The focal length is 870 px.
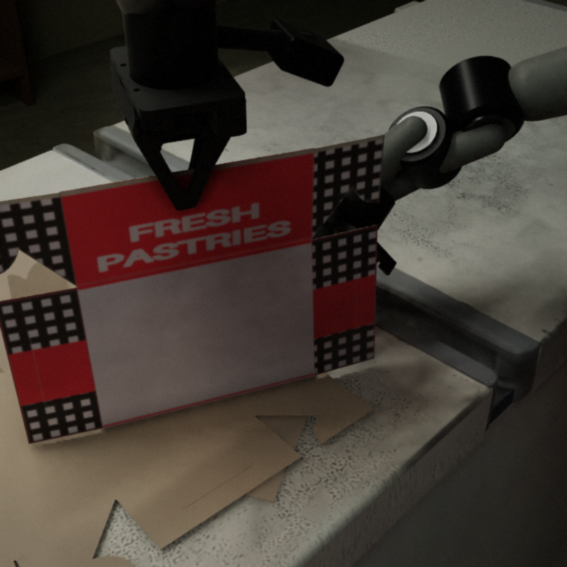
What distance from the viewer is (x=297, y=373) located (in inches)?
28.70

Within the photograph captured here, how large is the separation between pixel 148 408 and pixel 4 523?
0.138m

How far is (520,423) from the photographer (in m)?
0.872

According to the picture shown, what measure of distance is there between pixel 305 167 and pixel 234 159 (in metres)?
0.439

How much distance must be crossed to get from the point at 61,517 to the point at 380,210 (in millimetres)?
361

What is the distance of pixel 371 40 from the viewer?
1368 millimetres

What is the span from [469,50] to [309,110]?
1.074ft

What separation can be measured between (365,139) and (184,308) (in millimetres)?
185

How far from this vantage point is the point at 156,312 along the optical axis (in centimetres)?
65.3

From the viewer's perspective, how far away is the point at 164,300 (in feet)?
2.134

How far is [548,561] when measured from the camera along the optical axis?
126.1cm

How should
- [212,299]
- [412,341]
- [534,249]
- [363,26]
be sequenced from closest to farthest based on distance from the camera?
1. [212,299]
2. [412,341]
3. [534,249]
4. [363,26]

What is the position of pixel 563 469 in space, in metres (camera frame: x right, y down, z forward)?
(0.351, 0.233, 1.089)

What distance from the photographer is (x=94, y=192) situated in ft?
1.911

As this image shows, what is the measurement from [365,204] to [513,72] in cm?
16.5

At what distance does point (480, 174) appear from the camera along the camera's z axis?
1026 mm

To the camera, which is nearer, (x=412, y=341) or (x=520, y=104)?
(x=520, y=104)

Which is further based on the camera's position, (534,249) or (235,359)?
(534,249)

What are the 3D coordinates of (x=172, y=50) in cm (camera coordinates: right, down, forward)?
(-6.6, -13.8, 51.5)

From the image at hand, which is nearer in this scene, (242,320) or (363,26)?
(242,320)

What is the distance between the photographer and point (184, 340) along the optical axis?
26.55 inches

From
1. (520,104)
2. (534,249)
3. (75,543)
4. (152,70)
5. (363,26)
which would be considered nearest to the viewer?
(152,70)

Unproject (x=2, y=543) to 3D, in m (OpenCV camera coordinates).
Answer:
(-0.195, 0.181, 0.603)
